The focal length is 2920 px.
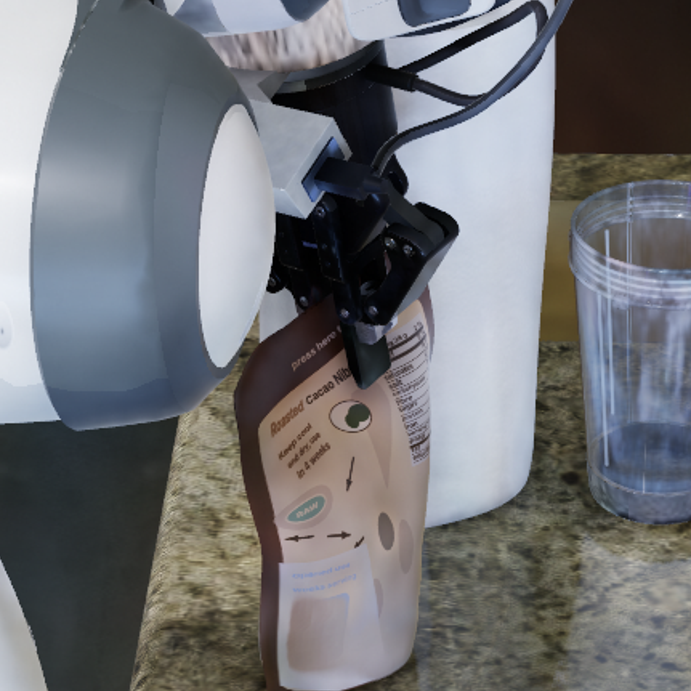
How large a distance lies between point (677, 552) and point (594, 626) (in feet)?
0.260

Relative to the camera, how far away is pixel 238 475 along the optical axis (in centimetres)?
156.7

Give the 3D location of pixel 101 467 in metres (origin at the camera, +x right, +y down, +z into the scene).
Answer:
(-0.180, 0.090, 2.155)

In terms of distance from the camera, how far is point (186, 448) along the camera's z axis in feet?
5.232

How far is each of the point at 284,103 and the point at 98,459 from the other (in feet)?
3.175

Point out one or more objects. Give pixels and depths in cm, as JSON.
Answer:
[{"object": "clear cup", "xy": [651, 467], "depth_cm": 149.5}, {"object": "brown pouch", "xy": [348, 440], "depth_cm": 134.1}]

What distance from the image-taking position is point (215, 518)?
1.531 meters

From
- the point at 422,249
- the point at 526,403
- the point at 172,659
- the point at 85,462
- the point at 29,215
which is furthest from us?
the point at 85,462

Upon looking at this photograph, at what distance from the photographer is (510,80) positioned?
1.202m

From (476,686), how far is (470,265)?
0.209m

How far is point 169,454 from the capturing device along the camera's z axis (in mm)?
2170

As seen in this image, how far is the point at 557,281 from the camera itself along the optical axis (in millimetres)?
1915

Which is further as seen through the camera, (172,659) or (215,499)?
(215,499)

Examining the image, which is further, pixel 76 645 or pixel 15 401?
pixel 76 645

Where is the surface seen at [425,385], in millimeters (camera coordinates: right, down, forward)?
(38, 19, 1371)

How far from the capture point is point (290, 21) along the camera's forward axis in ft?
3.644

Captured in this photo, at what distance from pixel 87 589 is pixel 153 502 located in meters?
0.117

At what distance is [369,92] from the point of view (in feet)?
4.073
